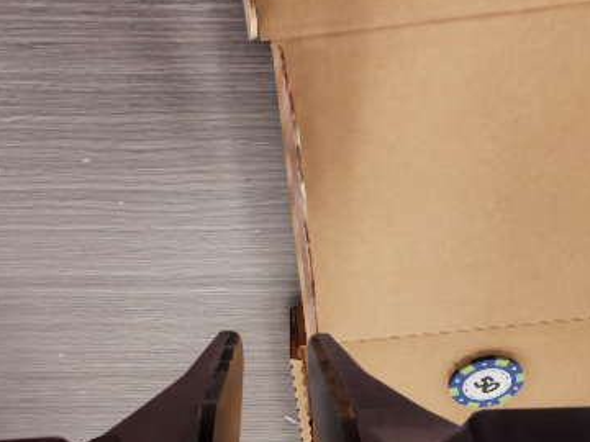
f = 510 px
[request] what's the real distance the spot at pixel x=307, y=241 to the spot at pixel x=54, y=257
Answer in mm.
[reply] 133 mm
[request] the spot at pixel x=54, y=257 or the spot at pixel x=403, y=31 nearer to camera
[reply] The spot at pixel x=403, y=31
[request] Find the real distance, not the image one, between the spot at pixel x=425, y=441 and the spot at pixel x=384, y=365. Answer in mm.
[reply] 216 mm
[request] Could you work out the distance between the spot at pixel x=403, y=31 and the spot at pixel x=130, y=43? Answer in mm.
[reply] 93 mm
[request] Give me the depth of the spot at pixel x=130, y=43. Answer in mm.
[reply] 177 mm
